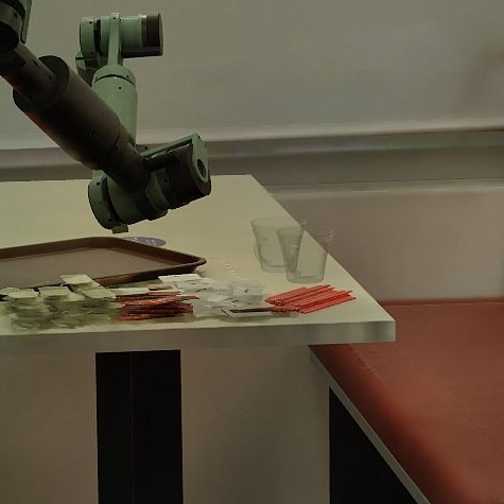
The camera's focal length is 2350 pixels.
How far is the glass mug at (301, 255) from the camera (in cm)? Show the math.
Actual span ≈ 6.7 cm
Edge pixels: (282, 255), (327, 255)
Span in pixels = 327 - 282 = 45 px
Depth = focal length * actual span / span in pixels = 2350 * 6.7 / 45 = 349.9 cm
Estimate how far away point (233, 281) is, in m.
3.337
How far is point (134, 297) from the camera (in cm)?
332.7
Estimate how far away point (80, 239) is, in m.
3.781
